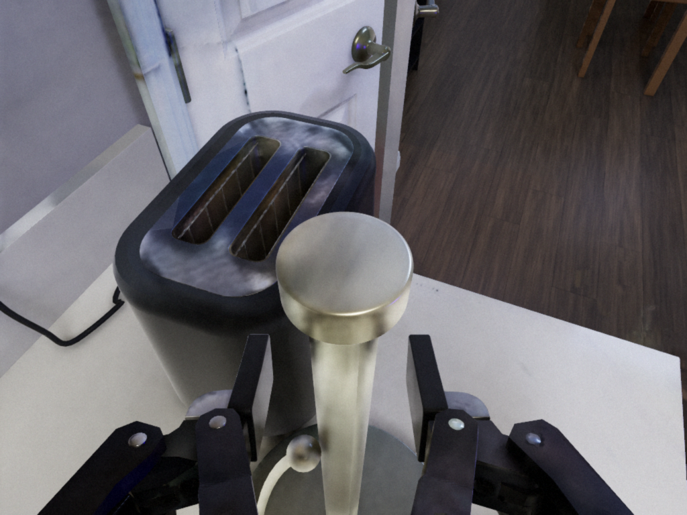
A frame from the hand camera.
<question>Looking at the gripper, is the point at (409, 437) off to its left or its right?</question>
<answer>right</answer>
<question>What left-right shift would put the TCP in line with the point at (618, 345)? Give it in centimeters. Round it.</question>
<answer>right: 29 centimeters</answer>
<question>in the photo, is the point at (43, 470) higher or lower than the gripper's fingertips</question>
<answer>lower</answer>
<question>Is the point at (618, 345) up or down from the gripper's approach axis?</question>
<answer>down</answer>
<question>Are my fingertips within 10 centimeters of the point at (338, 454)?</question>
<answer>yes</answer>
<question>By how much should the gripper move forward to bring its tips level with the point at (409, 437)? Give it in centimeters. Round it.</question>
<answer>18 centimeters</answer>
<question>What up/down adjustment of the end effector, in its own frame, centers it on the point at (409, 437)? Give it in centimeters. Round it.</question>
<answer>down: 23 centimeters</answer>
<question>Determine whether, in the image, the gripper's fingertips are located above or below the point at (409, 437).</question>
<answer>above</answer>
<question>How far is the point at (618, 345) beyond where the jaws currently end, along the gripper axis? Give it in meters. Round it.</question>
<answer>0.27 meters</answer>
